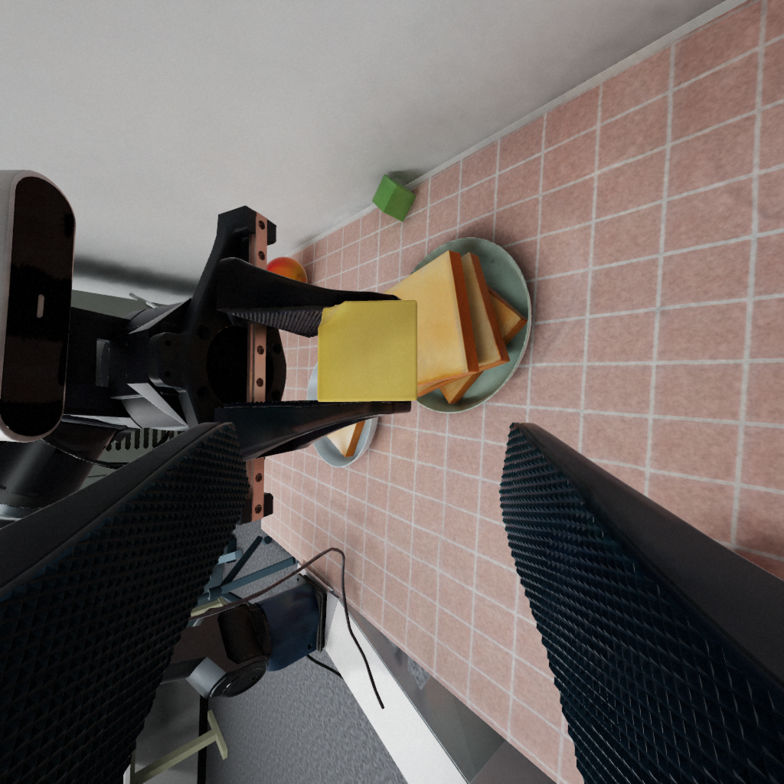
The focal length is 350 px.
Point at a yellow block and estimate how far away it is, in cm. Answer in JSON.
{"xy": [374, 344], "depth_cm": 11.9}
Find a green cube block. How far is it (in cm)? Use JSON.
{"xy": [393, 200], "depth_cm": 43.1}
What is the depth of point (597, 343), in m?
0.28
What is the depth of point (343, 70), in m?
0.30
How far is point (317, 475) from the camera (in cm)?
60.7
